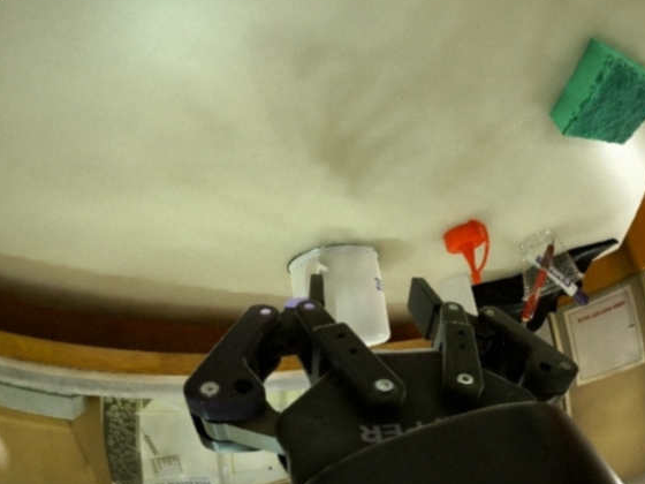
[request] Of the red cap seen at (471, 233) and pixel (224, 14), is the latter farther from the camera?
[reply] No
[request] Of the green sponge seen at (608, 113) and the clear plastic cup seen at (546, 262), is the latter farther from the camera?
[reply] Yes
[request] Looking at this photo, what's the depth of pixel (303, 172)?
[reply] 0.163m
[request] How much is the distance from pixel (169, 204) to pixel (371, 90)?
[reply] 0.140m
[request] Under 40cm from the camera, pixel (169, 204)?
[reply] Yes
